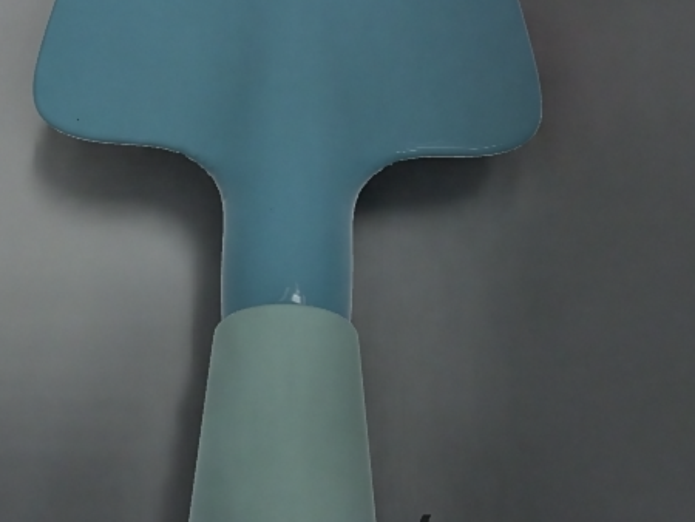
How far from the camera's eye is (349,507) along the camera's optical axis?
0.314 feet

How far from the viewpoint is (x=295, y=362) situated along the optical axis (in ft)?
0.331

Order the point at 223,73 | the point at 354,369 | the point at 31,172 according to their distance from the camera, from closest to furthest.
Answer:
1. the point at 354,369
2. the point at 223,73
3. the point at 31,172

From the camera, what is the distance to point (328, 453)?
97 millimetres

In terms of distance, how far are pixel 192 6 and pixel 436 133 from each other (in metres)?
0.036

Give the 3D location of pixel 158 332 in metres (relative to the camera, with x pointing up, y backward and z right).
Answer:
(-0.010, -0.137, -0.026)

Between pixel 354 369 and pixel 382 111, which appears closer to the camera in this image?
pixel 354 369

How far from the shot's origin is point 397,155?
0.124m

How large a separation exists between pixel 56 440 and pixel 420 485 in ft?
0.156

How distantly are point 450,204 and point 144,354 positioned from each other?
4.9 cm

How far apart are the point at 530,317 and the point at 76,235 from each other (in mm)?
65

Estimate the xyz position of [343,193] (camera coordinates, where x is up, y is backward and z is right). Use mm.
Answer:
(8, -117, 0)

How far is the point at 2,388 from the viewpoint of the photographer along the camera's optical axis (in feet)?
0.436

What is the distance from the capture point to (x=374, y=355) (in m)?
0.137

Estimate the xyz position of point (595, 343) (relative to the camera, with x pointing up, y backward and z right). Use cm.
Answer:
(-1.1, -13.8, 3.4)

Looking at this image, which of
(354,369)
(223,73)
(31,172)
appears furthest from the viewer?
(31,172)

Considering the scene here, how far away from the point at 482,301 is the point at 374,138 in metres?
0.031

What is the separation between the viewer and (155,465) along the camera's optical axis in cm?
12.9

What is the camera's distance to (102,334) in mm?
137

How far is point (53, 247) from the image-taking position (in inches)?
5.60

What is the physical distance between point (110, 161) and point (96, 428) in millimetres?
41

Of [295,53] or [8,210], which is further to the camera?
[8,210]
